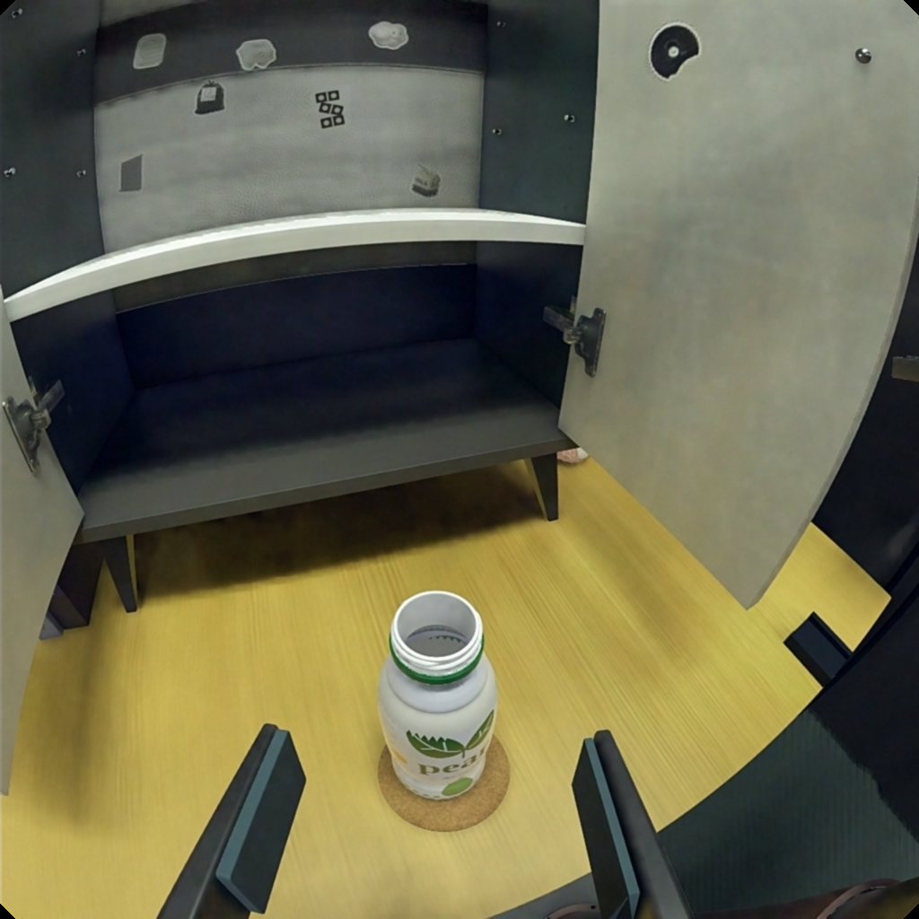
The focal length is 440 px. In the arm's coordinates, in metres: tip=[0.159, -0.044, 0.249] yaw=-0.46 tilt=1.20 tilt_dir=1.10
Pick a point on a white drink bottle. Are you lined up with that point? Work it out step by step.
White drink bottle: pixel (426, 660)
Going straight down, the gripper lands at: (439, 848)
Offset right in the picture ≈ -0.006 m
Offset up in the picture ≈ 0.054 m
Picture right, in the arm's axes = (cos(yaw), sin(yaw)) = (cos(-0.46), sin(-0.46)) = (0.896, -0.444)
Picture up, in the arm's axes = (-sin(yaw), cos(yaw)) = (0.444, 0.896)
Move = offset right * picture right + offset up * picture up = -0.006 * (0.896, -0.444) + 0.054 * (0.444, 0.896) = (0.019, 0.051) m
Target = tip + move = (0.159, -0.044) + (0.019, 0.051) = (0.178, 0.007) m
Length of the move = sqrt(0.019^2 + 0.051^2) = 0.054 m
Lined up (within 0.02 m)? 0.054 >= 0.02, so no
